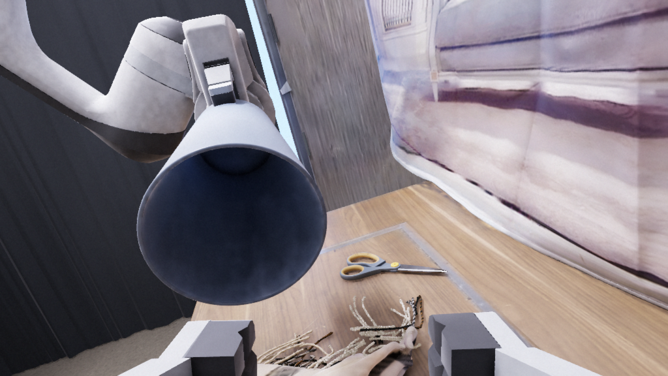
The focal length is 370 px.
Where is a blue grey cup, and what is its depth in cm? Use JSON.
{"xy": [247, 200], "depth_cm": 29.4}
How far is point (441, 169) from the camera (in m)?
0.951
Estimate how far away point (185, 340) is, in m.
0.076
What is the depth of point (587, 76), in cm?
45.4
